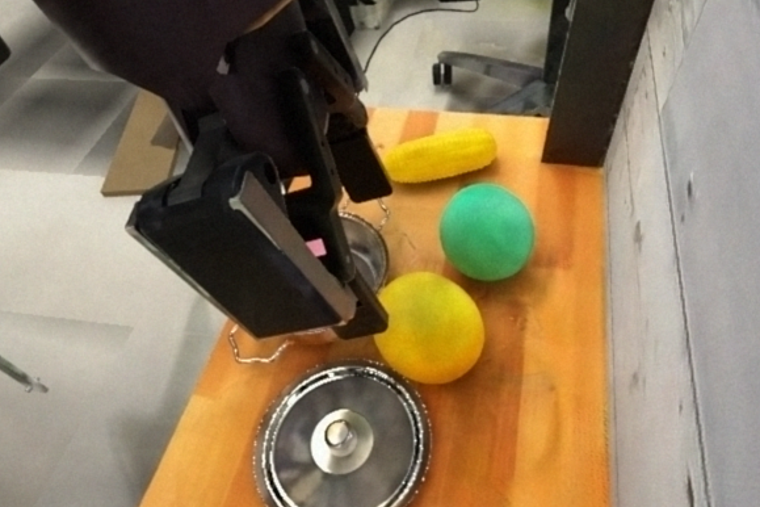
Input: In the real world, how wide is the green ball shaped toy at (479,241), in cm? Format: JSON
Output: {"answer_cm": 6.3}
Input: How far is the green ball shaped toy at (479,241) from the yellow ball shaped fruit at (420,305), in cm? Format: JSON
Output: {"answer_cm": 6.4}
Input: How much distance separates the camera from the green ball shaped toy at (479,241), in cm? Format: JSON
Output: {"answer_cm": 31.6}
